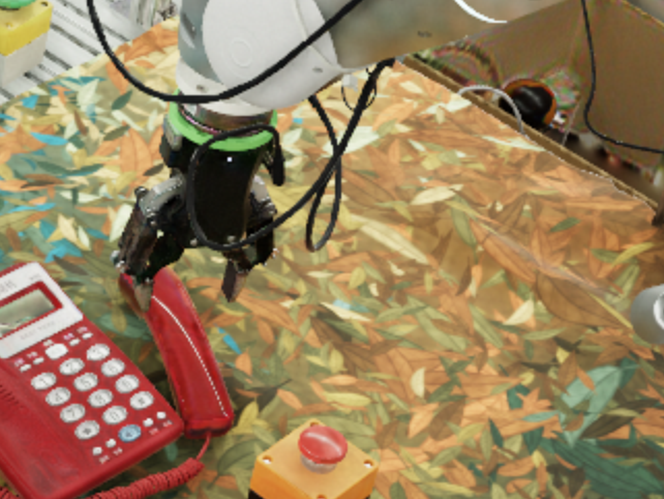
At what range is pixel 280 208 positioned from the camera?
2480 mm

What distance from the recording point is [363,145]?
8.467 ft

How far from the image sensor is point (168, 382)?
2.26 metres

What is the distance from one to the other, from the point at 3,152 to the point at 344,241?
0.33 meters

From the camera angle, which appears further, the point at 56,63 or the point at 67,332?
the point at 56,63

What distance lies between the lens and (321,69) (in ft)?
5.98

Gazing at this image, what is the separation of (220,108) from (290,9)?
262 millimetres

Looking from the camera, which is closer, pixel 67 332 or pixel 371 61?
pixel 371 61

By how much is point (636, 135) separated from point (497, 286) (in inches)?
53.15

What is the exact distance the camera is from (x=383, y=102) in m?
2.64

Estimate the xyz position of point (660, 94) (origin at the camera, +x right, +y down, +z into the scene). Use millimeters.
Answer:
(450, -213, 3702)

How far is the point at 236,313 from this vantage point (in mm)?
2346

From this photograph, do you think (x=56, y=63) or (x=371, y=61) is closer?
(x=371, y=61)

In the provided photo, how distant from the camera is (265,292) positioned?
7.810ft

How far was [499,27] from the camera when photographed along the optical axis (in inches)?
141.53

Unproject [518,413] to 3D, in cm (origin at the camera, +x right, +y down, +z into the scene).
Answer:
(16.0, 14.1, 232.5)

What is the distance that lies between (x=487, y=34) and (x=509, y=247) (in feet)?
3.73
